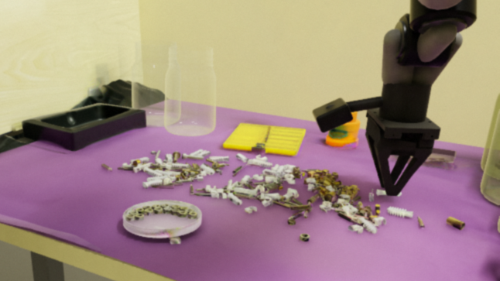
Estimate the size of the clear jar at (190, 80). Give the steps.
True span ≈ 16.6 cm
Opposite edges: (190, 45), (190, 136)
Apparent span = 136 − 45 = 91 px
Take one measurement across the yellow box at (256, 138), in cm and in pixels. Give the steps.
True span ≈ 12.3 cm
Opposite edges: (229, 136), (301, 142)
Apparent span = √((301 − 229)² + (142 − 136)²) = 72 px
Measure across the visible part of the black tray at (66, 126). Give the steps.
True span ≈ 20.7 cm
Opposite edges: (31, 139), (145, 114)
Apparent span = √((145 − 31)² + (139 − 114)²) = 117 px
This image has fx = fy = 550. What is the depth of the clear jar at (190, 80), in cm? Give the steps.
Depth = focal length × true span / apparent span = 550 × 16.6 / 91 = 100.3 cm
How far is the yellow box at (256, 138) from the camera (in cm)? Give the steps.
Depth = focal length × true span / apparent span = 550 × 12.3 / 72 = 94.0 cm
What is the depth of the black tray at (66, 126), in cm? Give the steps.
Depth = focal length × true span / apparent span = 550 × 20.7 / 117 = 97.3 cm
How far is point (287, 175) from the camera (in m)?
0.780
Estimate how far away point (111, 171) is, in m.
0.792
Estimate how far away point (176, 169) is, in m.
0.796
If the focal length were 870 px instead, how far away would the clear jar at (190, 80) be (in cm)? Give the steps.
Depth = focal length × true span / apparent span = 870 × 16.6 / 91 = 158.7 cm
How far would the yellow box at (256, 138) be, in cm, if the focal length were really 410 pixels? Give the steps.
Depth = focal length × true span / apparent span = 410 × 12.3 / 72 = 70.0 cm
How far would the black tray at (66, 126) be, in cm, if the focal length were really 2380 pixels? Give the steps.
Depth = focal length × true span / apparent span = 2380 × 20.7 / 117 = 421.1 cm
